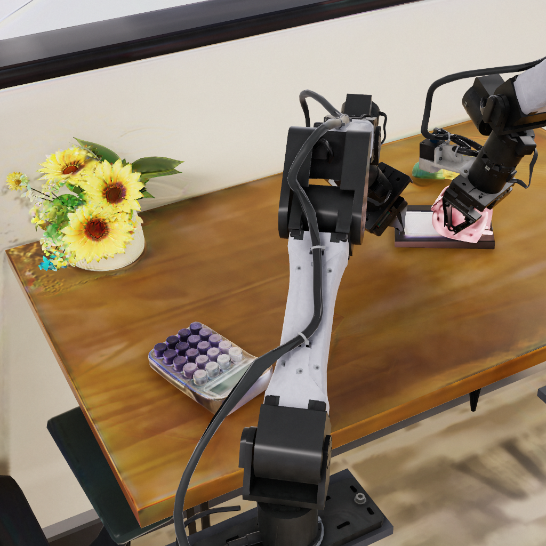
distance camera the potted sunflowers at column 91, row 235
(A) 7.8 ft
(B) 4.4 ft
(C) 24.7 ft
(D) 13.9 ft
B
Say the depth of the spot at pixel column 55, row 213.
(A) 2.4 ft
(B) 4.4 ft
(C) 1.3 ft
B
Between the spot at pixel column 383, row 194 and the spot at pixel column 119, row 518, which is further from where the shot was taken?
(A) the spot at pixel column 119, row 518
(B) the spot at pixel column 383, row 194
B
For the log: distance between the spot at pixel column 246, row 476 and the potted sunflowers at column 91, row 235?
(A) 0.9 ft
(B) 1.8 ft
B
